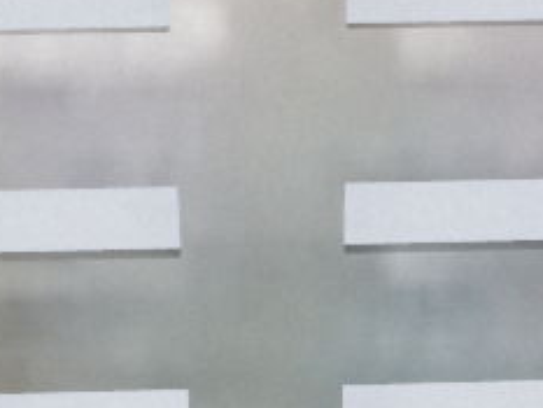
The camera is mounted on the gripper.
Input: Distance of point column 238, row 213 from the lens? Report lengths in millimetres. Reply in plain English.
Output: About 87 millimeters.
Input: Is point column 59, row 355 nearer than 60 millimeters to the camera or not?
Output: No.
Input: i need the depth for point column 327, row 392
Report lengths in millimetres. Reply in plain English.
Output: 92 millimeters from the camera.
Input: Looking at this photo, what's the depth of point column 215, row 206? Report lengths in millimetres. Reply in plain English.
Output: Around 86 millimeters.
Input: What's the z-distance of point column 367, row 92 from the camera? Report lengths in millimetres. Reply in plain English.
Output: The camera is 84 millimeters from point column 367, row 92.
Input: Could you estimate how far point column 285, row 92 is from the camera? Report lengths in millimetres. Reply in plain English.
Output: 83 millimeters.
